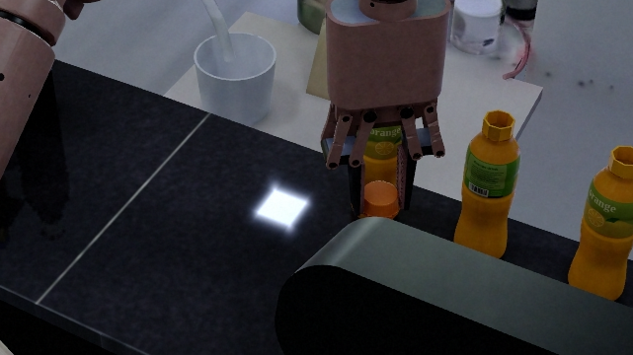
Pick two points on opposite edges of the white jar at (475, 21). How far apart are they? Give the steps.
Real span ≈ 9.0 cm
Opposite edges: (452, 18), (503, 25)
Span in the image = √((503 - 452)² + (25 - 18)²) = 51 px
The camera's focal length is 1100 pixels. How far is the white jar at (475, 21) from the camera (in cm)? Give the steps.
Distance from the camera = focal length · real span / span in the image = 1100 · 9.0 / 51 = 194.1 cm
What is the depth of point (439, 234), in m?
1.071
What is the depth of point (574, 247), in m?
1.050
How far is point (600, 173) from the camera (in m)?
0.932
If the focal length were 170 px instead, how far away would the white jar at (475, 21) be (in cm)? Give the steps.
Distance from the camera = focal length · real span / span in the image = 170 · 9.0 / 51 = 30.0 cm
